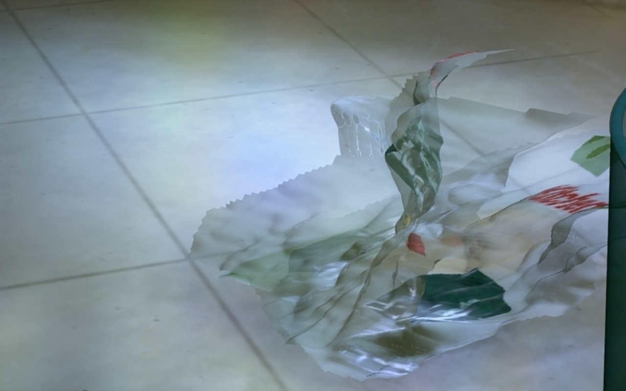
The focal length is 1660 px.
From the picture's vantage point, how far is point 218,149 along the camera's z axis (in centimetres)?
51.4

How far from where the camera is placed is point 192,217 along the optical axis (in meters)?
0.47

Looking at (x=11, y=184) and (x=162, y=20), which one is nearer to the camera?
(x=11, y=184)

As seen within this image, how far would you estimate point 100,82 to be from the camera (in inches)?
22.16

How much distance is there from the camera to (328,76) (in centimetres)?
57.3

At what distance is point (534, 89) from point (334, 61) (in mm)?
72

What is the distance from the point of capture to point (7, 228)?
46.1cm

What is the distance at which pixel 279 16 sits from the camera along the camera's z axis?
0.63m

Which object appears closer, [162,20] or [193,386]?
[193,386]

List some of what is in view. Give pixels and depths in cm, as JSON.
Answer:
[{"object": "crumpled clear plastic wrapper", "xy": [425, 272], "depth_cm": 38.3}]

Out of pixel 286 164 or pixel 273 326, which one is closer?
pixel 273 326

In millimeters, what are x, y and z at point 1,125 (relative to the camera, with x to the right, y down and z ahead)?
(-99, -22, 527)

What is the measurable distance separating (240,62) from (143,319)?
7.30 inches

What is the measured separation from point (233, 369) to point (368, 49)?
22.7 cm

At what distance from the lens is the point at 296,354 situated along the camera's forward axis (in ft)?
1.32

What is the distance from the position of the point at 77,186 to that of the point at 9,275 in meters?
0.06

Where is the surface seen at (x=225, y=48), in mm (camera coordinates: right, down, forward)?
(-32, -53, 597)

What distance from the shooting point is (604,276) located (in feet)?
1.46
